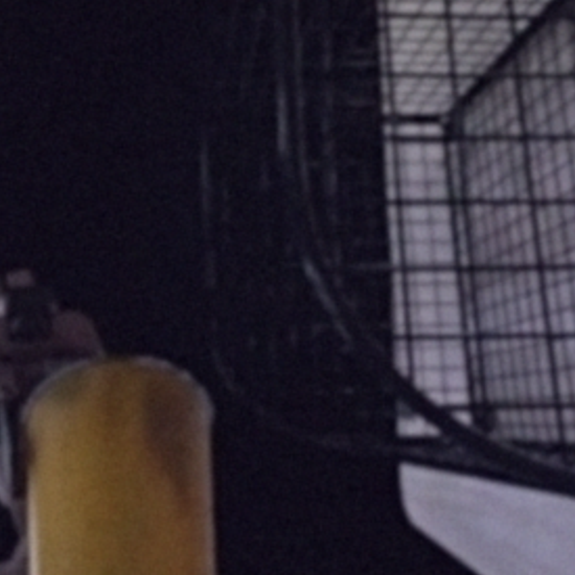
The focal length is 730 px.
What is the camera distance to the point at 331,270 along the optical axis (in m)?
0.13

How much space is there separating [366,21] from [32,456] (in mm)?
1404

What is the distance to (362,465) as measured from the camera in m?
1.46

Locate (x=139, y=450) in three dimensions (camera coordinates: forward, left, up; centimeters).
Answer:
(26.9, 5.6, -6.1)

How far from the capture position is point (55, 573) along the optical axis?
23.6 centimetres

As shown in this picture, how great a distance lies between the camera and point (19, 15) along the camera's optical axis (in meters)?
1.41

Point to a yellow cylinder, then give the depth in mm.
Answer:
(103, 527), 243 mm

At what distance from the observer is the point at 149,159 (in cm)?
142.5

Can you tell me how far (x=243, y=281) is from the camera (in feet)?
4.71

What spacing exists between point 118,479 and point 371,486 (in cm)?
126.1

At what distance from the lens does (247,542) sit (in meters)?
1.41

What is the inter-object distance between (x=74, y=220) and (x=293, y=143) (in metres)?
1.33

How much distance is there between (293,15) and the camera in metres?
0.14

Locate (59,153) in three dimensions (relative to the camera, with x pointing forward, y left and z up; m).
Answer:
(1.399, 0.455, 0.268)
